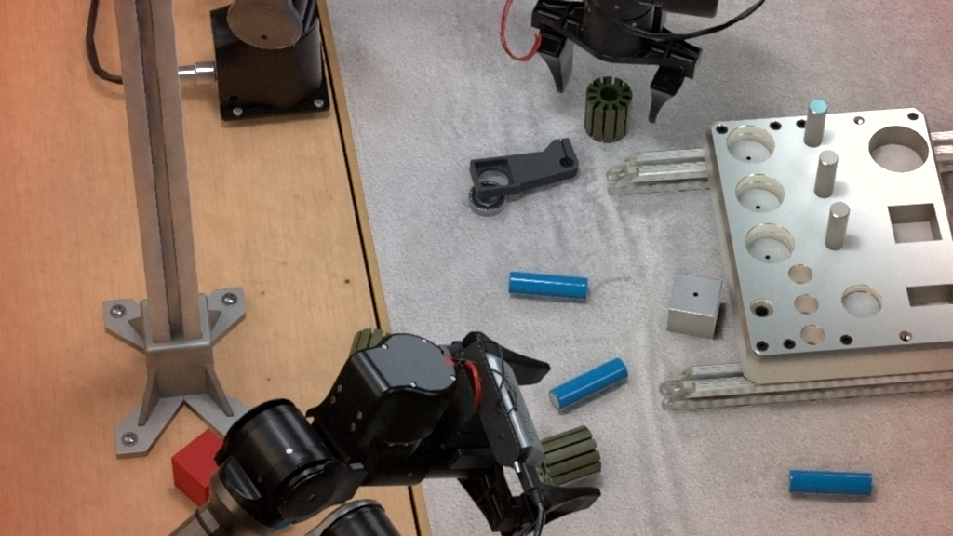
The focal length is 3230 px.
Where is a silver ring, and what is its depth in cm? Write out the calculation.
Position in the image: (492, 208)
Edges: (469, 198), (503, 209)
Span in pixels = √((503 − 469)² + (209 − 198)²) = 36 px
Physical span ≈ 3.0 cm
Depth = focal length × physical span ÷ span in pixels = 3230 × 3.0 ÷ 36 = 269.2 cm
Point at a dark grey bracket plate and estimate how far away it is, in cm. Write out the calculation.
Position in the image: (547, 161)
Edges: (472, 182), (577, 156)
Span in pixels = √((577 − 472)² + (182 − 156)²) = 108 px
Physical span ≈ 9.5 cm
Depth = focal length × physical span ÷ span in pixels = 3230 × 9.5 ÷ 108 = 284.1 cm
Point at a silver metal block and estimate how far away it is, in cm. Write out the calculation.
Position in the image: (695, 319)
Edges: (688, 334), (699, 276)
Span in pixels = √((699 − 688)² + (334 − 276)²) = 59 px
Physical span ≈ 4.9 cm
Depth = focal length × physical span ÷ span in pixels = 3230 × 4.9 ÷ 59 = 268.3 cm
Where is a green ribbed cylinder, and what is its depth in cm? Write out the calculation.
Position in the image: (605, 102)
Edges: (605, 143), (610, 76)
Span in pixels = √((610 − 605)² + (143 − 76)²) = 67 px
Physical span ≈ 5.8 cm
Depth = focal length × physical span ÷ span in pixels = 3230 × 5.8 ÷ 67 = 279.6 cm
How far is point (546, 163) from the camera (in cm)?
273.6
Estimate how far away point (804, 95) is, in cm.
280.6
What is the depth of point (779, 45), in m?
2.84
